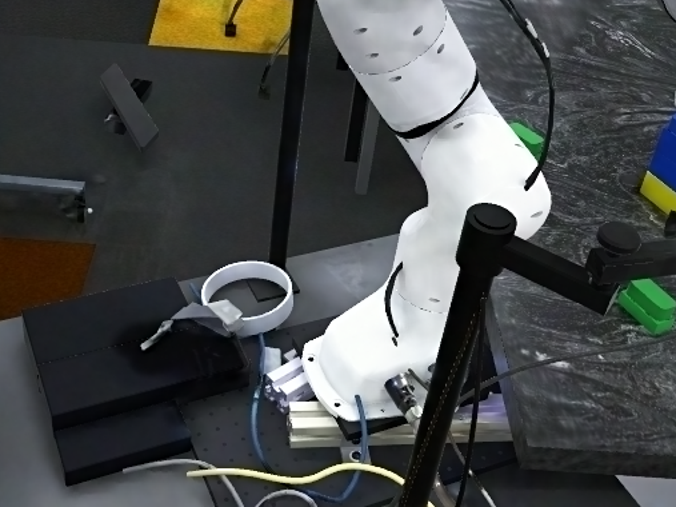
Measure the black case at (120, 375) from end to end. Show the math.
Real size ≈ 26.4 cm
Edges: (42, 398), (240, 342)
Size in pixels = √((240 - 42)² + (398 - 342)²) = 206 px
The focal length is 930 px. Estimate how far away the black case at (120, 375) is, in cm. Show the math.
Distance from the camera = focal length × real size / size in pixels = 930 × 26.4 / 206 = 119.2 cm
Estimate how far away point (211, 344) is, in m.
1.24
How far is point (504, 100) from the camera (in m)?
1.57
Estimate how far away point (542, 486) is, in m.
1.17
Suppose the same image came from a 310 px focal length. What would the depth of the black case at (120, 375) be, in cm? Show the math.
Distance from the camera = focal length × real size / size in pixels = 310 × 26.4 / 206 = 39.7 cm
